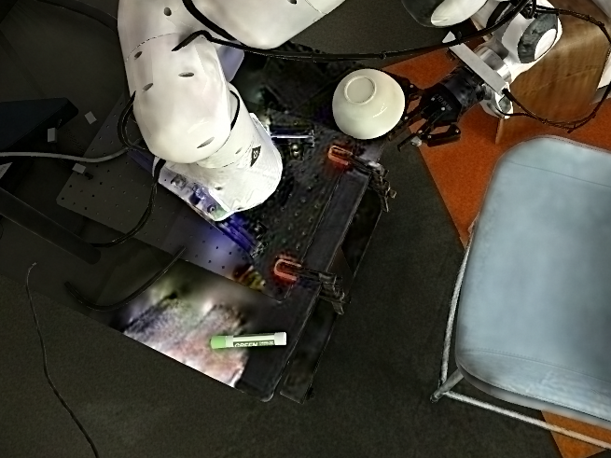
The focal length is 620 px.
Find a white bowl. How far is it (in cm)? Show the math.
Pixel: (370, 114)
Endpoints: (332, 104), (404, 104)
Size in pixels = 404 - 332 = 72 px
Actual size ~ 12.6 cm
Distance from the camera = focal length * actual size / size in pixels = 620 * 12.6 / 72 = 108.5 cm
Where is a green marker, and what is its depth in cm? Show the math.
Pixel: (239, 341)
Endpoints: (225, 341), (286, 338)
Size in pixels = sqrt((286 - 225)**2 + (341 - 338)**2) = 61 px
Actual size ~ 9.4 cm
Distance from the camera = focal length * actual size / size in pixels = 620 * 9.4 / 61 = 95.5 cm
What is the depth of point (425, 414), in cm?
158.7
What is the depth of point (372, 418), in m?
1.598
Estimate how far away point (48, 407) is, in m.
1.710
